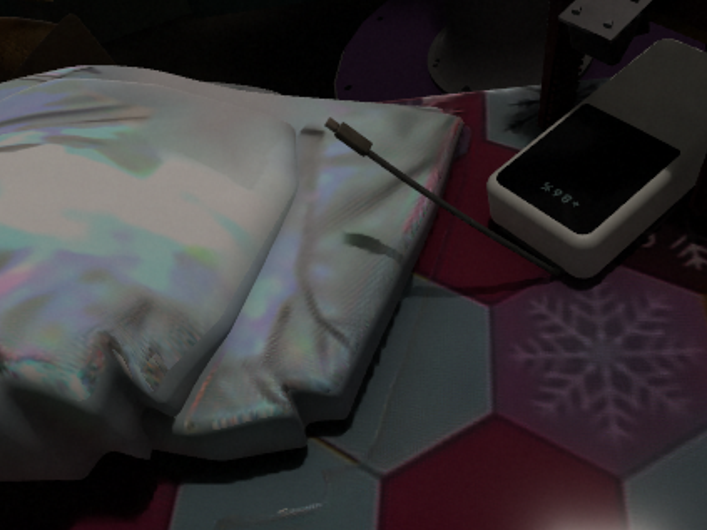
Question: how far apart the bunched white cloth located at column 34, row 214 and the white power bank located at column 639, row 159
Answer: 27.7cm

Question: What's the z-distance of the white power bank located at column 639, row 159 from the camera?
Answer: 35.2cm

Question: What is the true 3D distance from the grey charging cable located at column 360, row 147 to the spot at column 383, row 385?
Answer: 11.1cm

